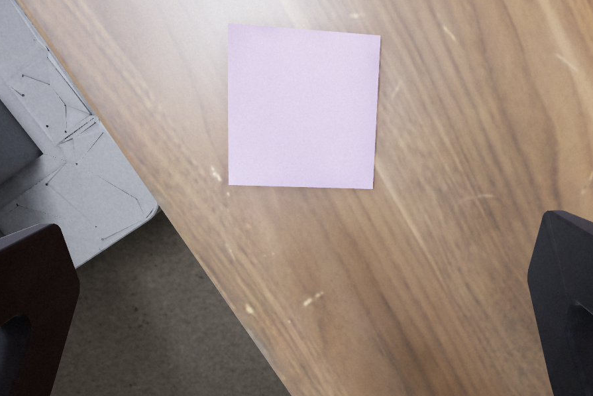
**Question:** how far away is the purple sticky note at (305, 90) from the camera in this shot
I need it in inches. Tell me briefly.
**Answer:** It's 10.4 inches away.

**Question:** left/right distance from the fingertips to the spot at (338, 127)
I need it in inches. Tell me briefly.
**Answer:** About 0.3 inches to the right, I think.

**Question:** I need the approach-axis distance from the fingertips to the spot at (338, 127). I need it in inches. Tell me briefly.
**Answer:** Roughly 7.0 inches.

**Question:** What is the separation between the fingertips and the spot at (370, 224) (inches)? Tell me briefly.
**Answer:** Around 7.9 inches, I'd say.

